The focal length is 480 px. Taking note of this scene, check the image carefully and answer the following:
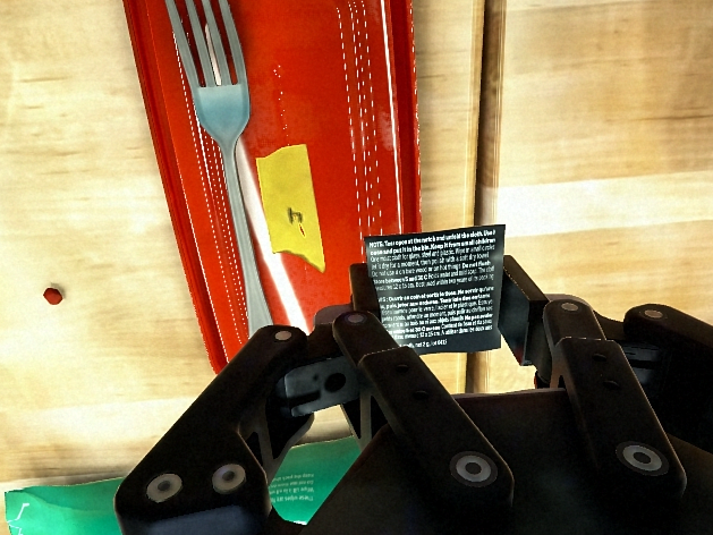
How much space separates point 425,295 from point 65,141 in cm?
18.4

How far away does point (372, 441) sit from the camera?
92 millimetres

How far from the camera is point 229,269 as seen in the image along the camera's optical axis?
0.237 meters

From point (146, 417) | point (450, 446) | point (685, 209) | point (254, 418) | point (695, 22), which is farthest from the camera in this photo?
point (146, 417)

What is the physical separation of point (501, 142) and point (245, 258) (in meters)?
0.136

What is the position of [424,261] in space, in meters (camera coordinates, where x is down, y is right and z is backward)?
(-0.002, 0.021, -0.151)

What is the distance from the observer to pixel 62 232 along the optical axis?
9.41 inches

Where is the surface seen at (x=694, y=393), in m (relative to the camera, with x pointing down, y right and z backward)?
(0.031, 0.082, -0.118)

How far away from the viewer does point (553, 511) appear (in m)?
0.072

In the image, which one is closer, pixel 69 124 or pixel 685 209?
pixel 69 124

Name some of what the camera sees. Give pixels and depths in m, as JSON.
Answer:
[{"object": "silver fork", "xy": [221, 117], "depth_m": 0.207}]

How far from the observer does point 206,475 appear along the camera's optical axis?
0.254 feet

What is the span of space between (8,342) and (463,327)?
0.815ft

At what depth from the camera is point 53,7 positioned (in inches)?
7.95

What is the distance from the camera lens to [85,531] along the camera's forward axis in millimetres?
265

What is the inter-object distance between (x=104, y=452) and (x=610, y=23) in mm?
357

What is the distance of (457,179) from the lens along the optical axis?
0.241 meters

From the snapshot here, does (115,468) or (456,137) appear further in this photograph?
(115,468)
